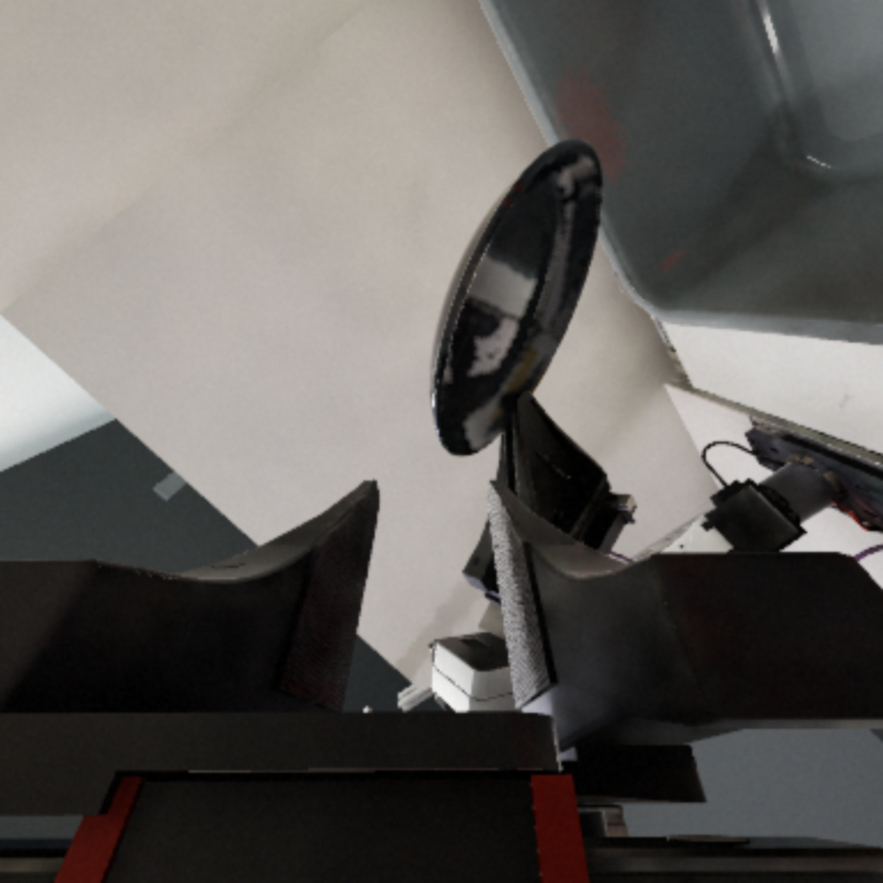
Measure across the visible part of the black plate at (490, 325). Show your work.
Real size: about 13.9 cm
Opposite edges: (450, 452), (575, 138)
Size in pixels = sqrt((575 - 450)^2 + (452 - 138)^2) = 338 px
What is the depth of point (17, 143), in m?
0.38
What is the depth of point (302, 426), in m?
0.71
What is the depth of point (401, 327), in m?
0.68
